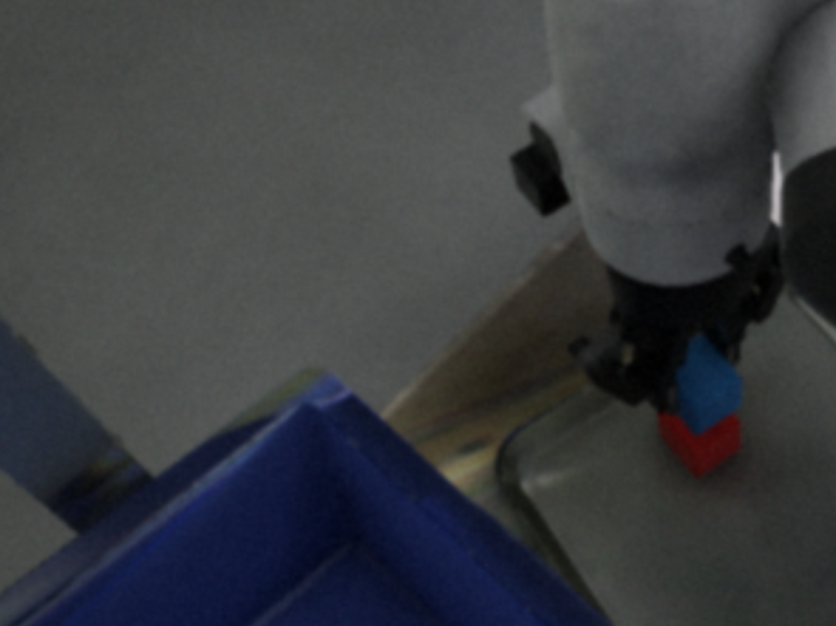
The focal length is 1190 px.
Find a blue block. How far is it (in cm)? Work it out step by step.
Pixel: (704, 392)
Edges: (680, 402), (728, 362)
Size in pixels = √((728 - 680)² + (402 - 362)²) = 62 px
Physical size ≈ 3.6 cm
Distance = focal length × physical size / size in pixels = 1190 × 3.6 / 62 = 69.1 cm
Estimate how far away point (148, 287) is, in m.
1.826
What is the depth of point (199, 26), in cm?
214.8
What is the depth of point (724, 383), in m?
0.665
